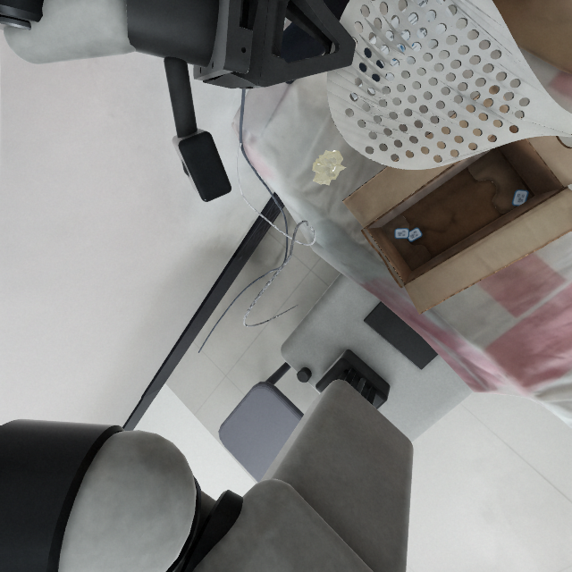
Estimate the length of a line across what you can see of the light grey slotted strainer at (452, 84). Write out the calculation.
Physical size ≈ 16.3 cm
Opposite edges: (327, 84), (541, 84)
Size in the image = 541 - 327 = 214 px
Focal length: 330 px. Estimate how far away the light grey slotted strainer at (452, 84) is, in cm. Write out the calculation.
Depth = focal length · physical size / size in the image = 330 · 16.3 / 214 = 25.1 cm
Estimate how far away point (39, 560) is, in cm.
14.7
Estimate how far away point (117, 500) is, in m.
0.161
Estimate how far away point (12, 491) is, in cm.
15.6
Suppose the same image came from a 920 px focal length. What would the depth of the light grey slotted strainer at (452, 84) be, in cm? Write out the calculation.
Depth = focal length · physical size / size in the image = 920 · 16.3 / 214 = 70.1 cm
